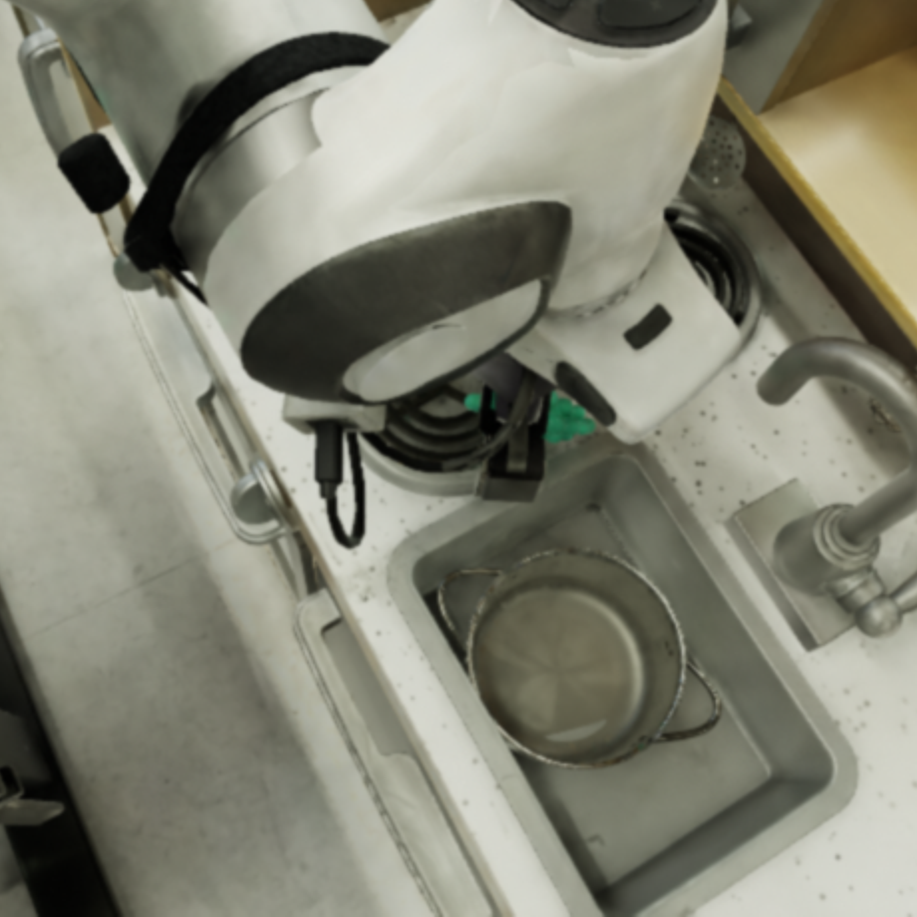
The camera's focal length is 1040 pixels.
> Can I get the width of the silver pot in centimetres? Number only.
13
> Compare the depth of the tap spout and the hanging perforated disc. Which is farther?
hanging perforated disc
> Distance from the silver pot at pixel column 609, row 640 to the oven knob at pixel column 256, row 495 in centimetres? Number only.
25
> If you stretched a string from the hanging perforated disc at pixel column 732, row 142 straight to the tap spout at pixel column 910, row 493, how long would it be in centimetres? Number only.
25
